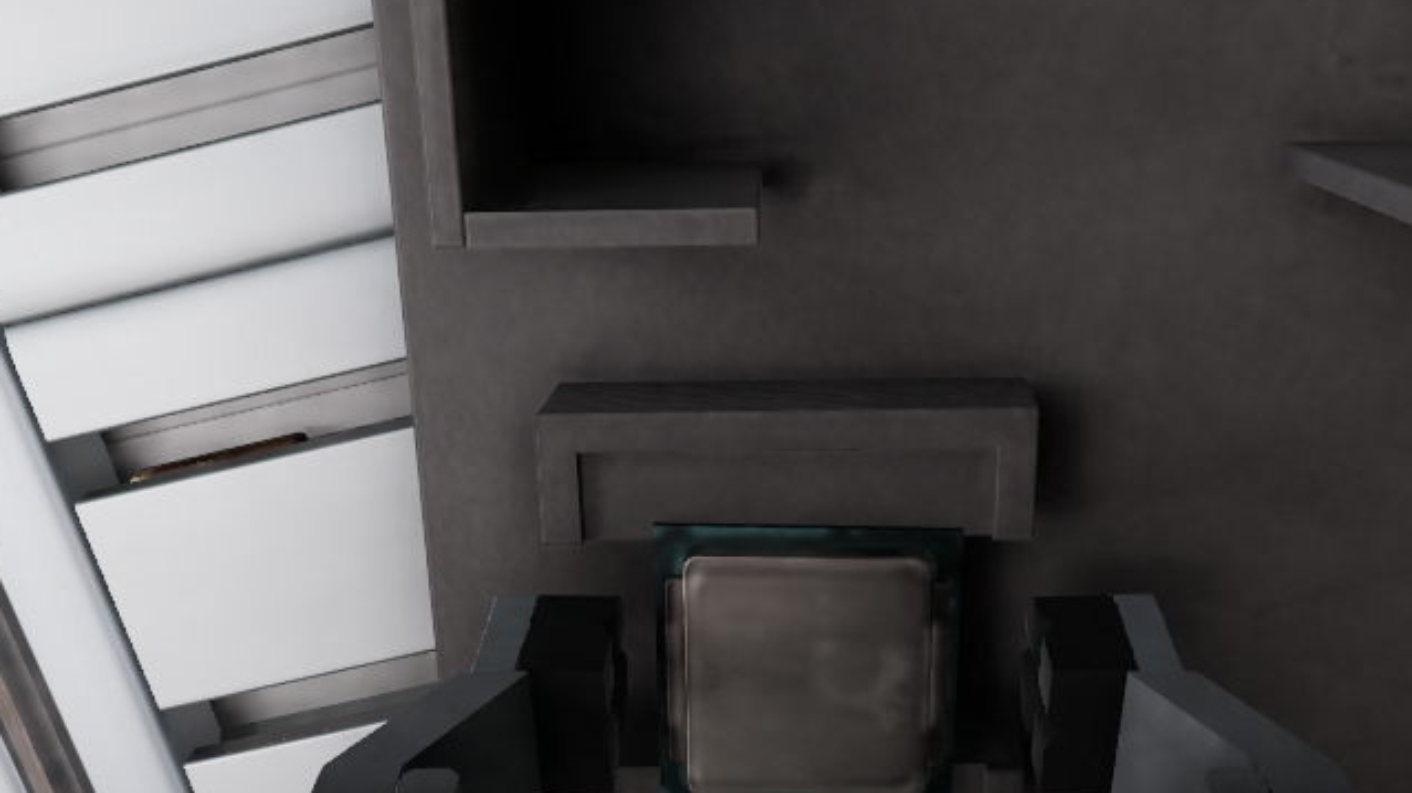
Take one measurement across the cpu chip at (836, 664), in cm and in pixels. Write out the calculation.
Actual size ≈ 3.6 cm
Opposite edges: (656, 661), (956, 666)
Apparent size = sqrt((956 - 656)^2 + (666 - 661)^2) = 300 px
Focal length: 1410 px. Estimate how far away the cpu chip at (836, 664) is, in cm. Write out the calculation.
Depth = focal length * actual size / apparent size = 1410 * 3.6 / 300 = 16.9 cm
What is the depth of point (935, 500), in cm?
16.8
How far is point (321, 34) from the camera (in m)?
0.167
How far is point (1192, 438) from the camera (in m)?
0.178
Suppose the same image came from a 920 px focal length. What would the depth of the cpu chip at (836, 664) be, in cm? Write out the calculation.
Depth = focal length * actual size / apparent size = 920 * 3.6 / 300 = 11.0 cm
